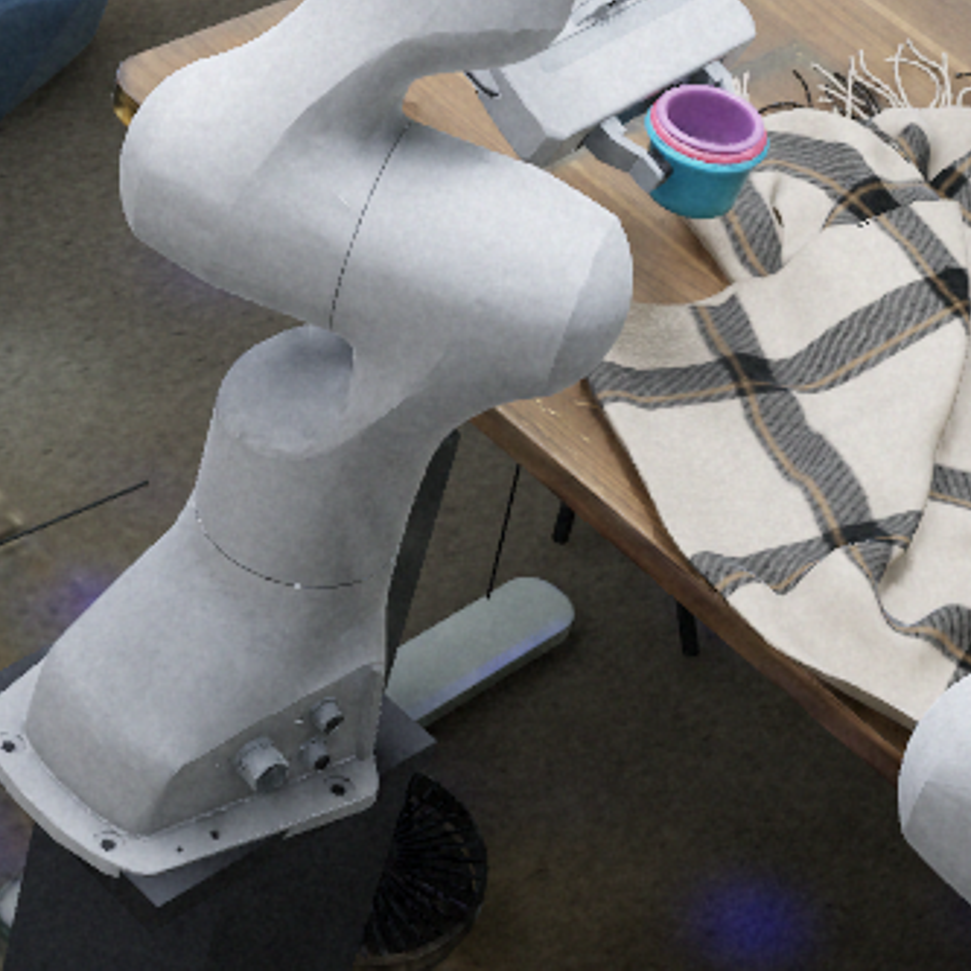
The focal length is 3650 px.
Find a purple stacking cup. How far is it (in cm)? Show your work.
Position in the image: (701, 112)
Edges: (656, 102), (760, 137)
Size in pixels = √((760 - 656)² + (137 - 102)²) = 110 px
Physical size ≈ 6.5 cm
Distance = focal length · physical size / size in pixels = 3650 · 6.5 / 110 = 215.7 cm
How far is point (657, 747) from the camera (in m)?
3.26
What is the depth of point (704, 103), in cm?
218.5
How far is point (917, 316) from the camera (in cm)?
229.7
